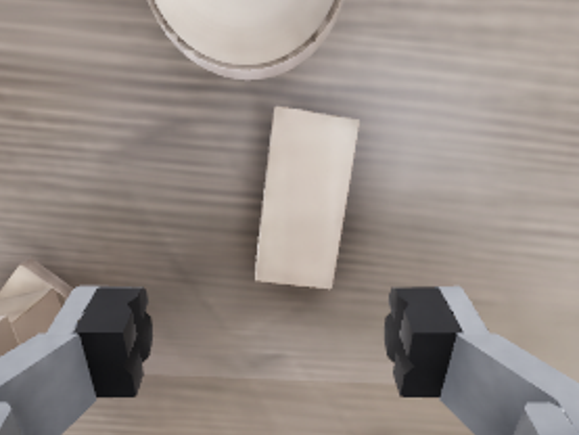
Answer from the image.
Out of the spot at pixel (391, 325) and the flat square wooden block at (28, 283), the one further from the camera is the flat square wooden block at (28, 283).
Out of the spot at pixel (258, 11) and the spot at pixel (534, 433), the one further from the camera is the spot at pixel (258, 11).
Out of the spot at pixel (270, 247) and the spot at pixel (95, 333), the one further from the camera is the spot at pixel (270, 247).
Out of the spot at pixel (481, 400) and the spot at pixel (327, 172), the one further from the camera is the spot at pixel (327, 172).
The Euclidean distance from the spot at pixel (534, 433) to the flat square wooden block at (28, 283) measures 17.0 cm.
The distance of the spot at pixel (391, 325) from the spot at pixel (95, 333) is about 6.3 cm.
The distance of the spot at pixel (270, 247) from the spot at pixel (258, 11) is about 9.0 cm.
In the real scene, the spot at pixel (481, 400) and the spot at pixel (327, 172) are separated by 9.1 cm, point to point.
